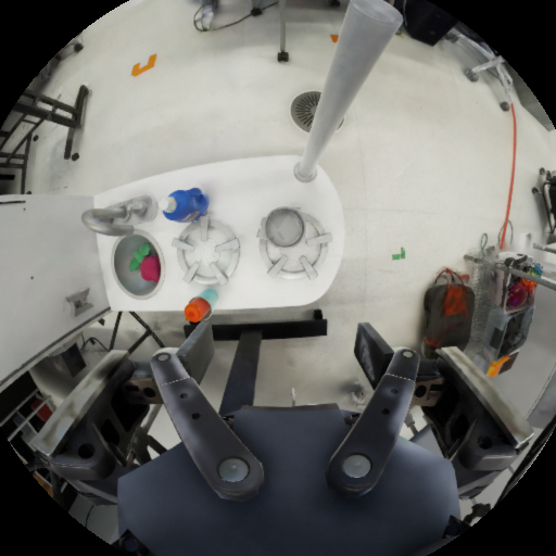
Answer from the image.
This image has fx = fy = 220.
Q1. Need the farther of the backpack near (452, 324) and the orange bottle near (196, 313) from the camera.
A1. The backpack

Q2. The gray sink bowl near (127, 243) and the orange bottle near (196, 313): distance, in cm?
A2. 28.1 centimeters

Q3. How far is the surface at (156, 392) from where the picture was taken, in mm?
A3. 70 millimeters

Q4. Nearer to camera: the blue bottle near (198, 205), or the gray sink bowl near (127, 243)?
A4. The blue bottle

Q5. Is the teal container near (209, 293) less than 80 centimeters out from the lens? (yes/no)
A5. Yes

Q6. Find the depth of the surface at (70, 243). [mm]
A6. 315 millimeters

